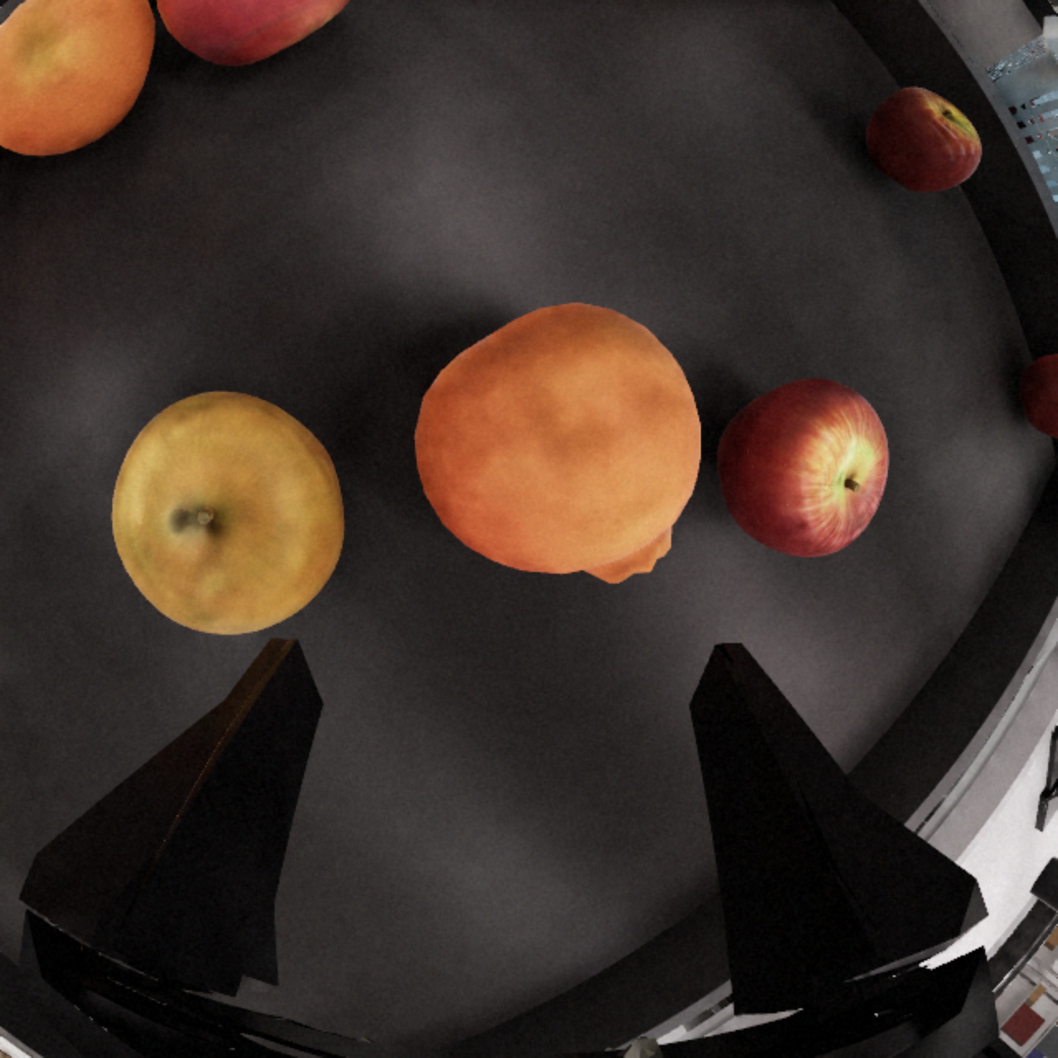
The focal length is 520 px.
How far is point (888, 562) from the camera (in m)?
0.288
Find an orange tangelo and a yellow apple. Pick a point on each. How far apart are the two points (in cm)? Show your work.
Orange tangelo: pixel (548, 442), depth ≈ 13.7 cm
Yellow apple: pixel (199, 531), depth ≈ 13.8 cm
Offset across the image ≈ 10.9 cm
Depth offset = 13.8 − 13.7 = 0.1 cm
Total distance = √(offset across the image² + depth offset²) = √(10.9² + 0.1²) = 10.9 cm
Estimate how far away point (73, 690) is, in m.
0.190
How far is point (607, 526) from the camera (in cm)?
15.1
